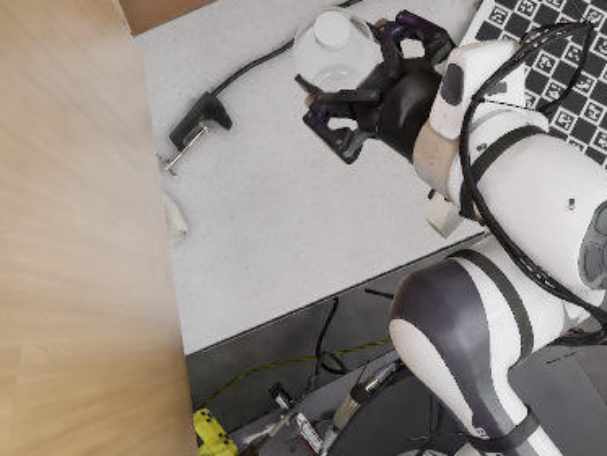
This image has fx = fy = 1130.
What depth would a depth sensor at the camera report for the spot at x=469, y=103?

Along the camera's viewing axis, the spot at x=469, y=103 is 0.87 meters out.

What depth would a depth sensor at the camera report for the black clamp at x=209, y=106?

Along the camera's viewing axis, the black clamp at x=209, y=106 is 1.62 meters out.

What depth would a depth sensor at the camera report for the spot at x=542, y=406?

Along the camera's viewing axis, the spot at x=542, y=406 is 1.64 meters out.

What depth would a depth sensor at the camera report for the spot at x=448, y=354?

Along the camera's viewing axis, the spot at x=448, y=354 is 0.85 meters out.

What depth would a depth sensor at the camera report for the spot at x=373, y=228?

Along the camera's viewing axis, the spot at x=373, y=228 is 1.62 meters out.

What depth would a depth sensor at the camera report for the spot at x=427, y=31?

Along the camera's viewing axis, the spot at x=427, y=31 is 0.98 meters out.

